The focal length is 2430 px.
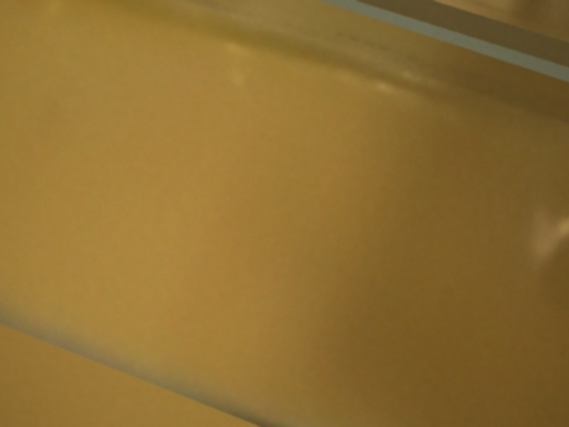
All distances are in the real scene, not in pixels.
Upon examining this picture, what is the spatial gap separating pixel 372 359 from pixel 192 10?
0.16 meters

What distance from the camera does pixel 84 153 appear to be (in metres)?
0.89

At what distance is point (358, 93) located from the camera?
0.90 metres

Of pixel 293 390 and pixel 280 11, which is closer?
pixel 293 390

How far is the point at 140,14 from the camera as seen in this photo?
916mm

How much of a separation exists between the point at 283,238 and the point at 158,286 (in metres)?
0.05

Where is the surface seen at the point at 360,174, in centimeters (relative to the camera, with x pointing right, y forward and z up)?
(2.8, 88.3, 1.4)

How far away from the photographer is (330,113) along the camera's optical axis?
89.5 centimetres

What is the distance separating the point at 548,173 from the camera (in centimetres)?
88.0

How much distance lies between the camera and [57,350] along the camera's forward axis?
0.86 metres

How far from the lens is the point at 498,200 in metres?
0.88

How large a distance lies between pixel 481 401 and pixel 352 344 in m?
0.05

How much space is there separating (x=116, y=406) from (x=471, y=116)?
0.17 m

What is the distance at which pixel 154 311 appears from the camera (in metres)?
0.86

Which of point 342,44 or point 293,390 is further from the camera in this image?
point 342,44

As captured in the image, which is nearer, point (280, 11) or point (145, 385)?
point (145, 385)

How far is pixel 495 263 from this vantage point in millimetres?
866

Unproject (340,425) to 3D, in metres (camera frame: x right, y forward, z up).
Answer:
(0.019, 0.843, -0.074)

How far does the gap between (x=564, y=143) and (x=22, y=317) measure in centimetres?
20.6

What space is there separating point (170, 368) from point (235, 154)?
8.7 centimetres

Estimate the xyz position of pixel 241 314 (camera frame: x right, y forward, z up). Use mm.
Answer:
(-15, 862, -36)
